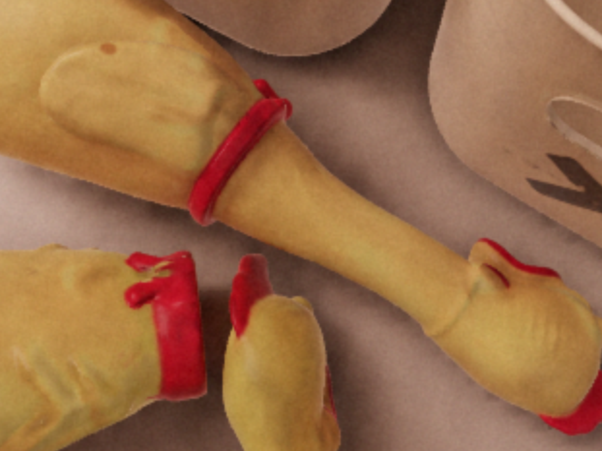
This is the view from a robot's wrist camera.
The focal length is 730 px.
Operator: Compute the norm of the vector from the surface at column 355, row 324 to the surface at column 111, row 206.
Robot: Approximately 4.1 inches.
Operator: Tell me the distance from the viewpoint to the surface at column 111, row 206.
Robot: Around 11.2 inches.
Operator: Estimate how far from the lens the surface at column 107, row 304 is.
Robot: Maybe 8.8 inches.
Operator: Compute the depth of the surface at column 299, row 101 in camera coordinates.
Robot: That's 11.5 inches.
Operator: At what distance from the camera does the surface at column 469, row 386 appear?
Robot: The surface at column 469, row 386 sits about 10.7 inches away.
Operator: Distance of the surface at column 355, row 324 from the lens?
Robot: It's about 10.9 inches away.
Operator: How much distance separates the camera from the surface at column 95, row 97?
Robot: I'd say 8.3 inches.
